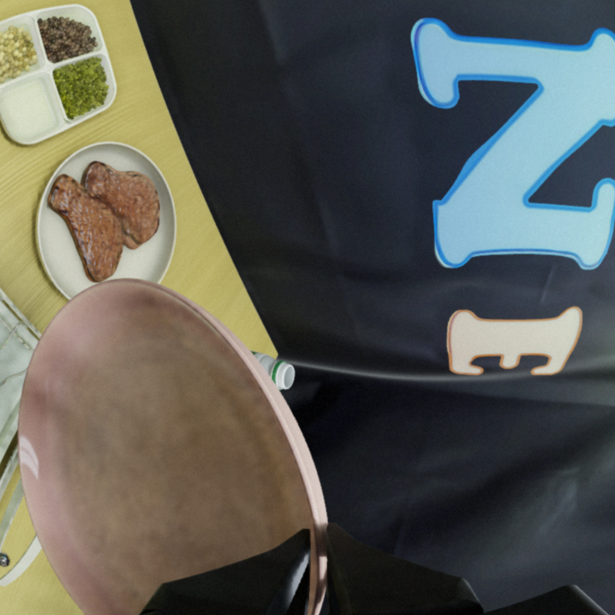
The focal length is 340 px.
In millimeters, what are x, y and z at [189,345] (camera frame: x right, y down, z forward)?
(-54, 17, 147)

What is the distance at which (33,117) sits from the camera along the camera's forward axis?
24.1 centimetres

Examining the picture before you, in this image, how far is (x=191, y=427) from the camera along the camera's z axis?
14.0cm

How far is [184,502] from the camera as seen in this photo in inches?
5.21

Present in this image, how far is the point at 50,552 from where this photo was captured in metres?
0.128

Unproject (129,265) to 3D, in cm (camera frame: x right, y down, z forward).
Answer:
(-24.3, -5.6, 41.1)

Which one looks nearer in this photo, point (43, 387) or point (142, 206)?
point (43, 387)

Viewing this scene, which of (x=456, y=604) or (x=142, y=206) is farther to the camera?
(x=142, y=206)

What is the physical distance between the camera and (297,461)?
9.2cm

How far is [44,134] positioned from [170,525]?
389mm

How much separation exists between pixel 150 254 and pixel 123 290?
334 millimetres

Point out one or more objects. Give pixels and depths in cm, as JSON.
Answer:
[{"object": "white divided dish", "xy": [33, 92], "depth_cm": 23.0}]

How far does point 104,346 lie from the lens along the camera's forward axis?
0.551ft

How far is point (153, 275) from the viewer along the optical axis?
43.7 centimetres

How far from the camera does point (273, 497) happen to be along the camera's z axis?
0.120 m

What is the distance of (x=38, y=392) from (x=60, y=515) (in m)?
0.085

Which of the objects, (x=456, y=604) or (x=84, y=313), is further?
(x=84, y=313)

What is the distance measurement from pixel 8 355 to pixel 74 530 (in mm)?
212
